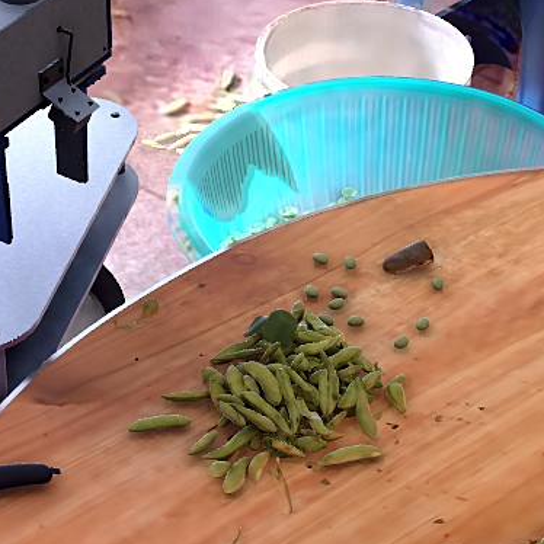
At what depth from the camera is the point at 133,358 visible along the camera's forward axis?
152.7 centimetres

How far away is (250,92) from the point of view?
10.602 feet

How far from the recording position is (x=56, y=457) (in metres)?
1.437

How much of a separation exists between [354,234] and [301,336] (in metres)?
0.181

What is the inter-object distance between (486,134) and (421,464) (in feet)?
2.387

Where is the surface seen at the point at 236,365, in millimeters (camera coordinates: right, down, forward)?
(-27, 70, 1522)

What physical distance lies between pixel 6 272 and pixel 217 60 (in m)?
1.136

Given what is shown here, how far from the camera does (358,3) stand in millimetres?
2822

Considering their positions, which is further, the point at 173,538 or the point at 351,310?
the point at 351,310

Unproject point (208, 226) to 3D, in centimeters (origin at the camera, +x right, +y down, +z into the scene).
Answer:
(-6.3, -4.6, 202.3)

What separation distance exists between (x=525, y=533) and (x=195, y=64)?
2000mm

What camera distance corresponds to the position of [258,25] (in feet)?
11.163

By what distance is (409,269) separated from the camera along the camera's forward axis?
161.5cm

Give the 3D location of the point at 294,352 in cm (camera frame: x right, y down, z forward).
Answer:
(1.7, 6.0, 150.6)

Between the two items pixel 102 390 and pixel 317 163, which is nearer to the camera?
pixel 102 390

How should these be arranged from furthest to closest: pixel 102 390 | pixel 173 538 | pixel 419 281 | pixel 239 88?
pixel 239 88 > pixel 419 281 > pixel 102 390 > pixel 173 538

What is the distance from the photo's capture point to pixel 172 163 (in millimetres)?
3064

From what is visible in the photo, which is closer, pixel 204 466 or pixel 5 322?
pixel 204 466

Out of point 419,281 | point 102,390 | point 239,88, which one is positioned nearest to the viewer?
point 102,390

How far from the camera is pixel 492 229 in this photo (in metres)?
1.670

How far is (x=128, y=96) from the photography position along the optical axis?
10.547 feet

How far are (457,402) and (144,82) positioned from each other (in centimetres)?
183.3

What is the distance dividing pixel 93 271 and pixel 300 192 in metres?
0.358
